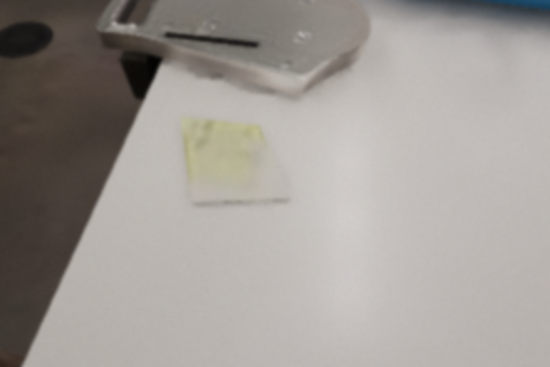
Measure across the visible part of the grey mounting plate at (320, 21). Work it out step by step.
True span ≈ 27.5 cm
Edge pixels: (98, 34), (369, 34)
Span in the image = 369 - 98 = 271 px
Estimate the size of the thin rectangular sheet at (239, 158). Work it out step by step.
True span ≈ 7.3 cm
Edge pixels: (185, 160), (273, 157)
Span in the image = √((273 - 185)² + (160 - 157)²) = 88 px
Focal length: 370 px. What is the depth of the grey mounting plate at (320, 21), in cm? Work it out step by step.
Distance from the camera = focal length · true span / span in the image = 370 · 27.5 / 271 = 37.5 cm
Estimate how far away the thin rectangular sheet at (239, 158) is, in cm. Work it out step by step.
Distance from the camera = focal length · true span / span in the image = 370 · 7.3 / 88 = 30.7 cm
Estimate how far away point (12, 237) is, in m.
0.950
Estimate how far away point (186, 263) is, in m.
0.260
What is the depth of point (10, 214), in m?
0.985
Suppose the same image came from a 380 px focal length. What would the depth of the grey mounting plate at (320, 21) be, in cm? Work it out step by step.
Distance from the camera = focal length · true span / span in the image = 380 · 27.5 / 271 = 38.6 cm
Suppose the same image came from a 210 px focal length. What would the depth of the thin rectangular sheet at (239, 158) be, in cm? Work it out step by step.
Distance from the camera = focal length · true span / span in the image = 210 · 7.3 / 88 = 17.4 cm
